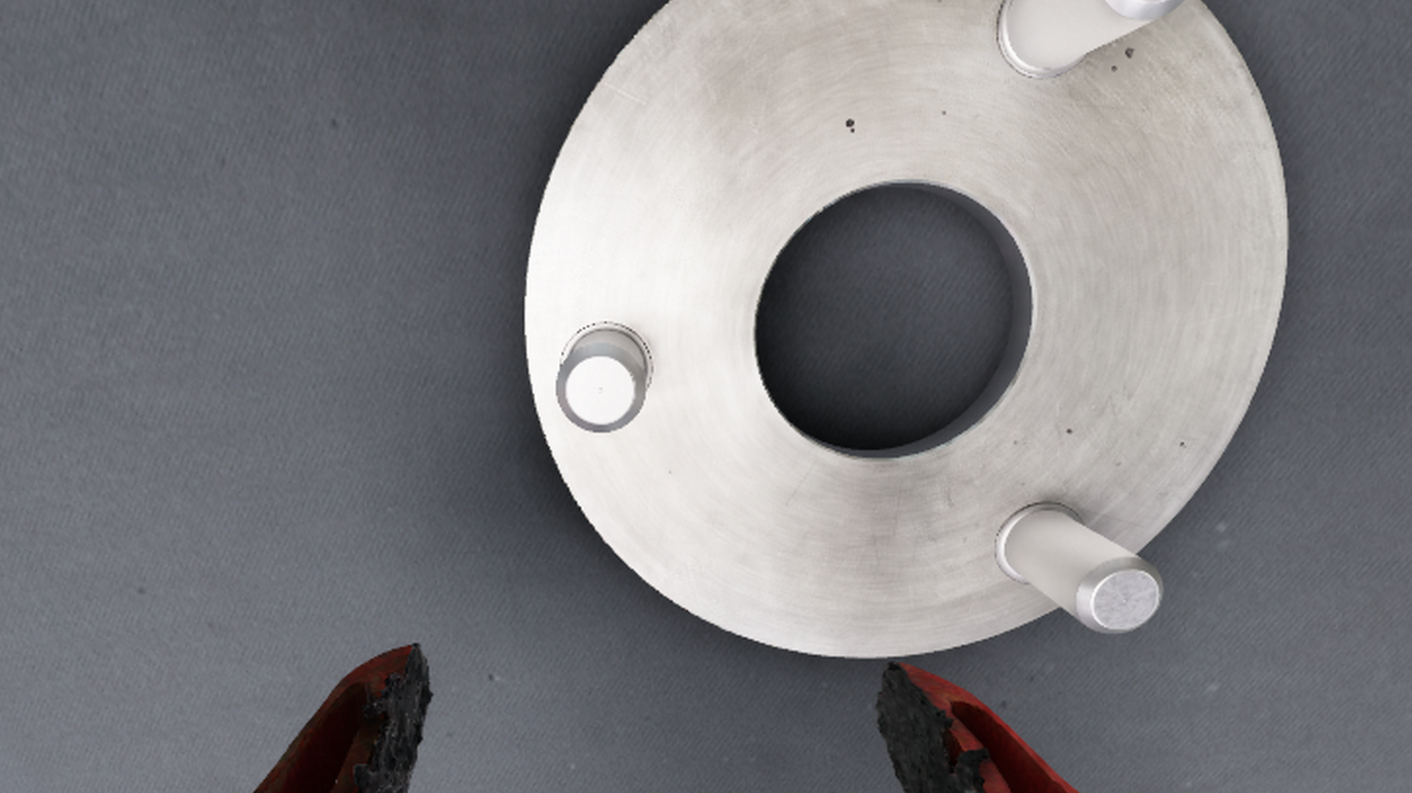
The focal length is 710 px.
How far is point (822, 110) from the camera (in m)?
0.122
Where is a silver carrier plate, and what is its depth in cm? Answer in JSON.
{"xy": [759, 86], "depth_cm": 12.1}
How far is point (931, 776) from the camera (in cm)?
8.2
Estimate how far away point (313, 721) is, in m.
0.078
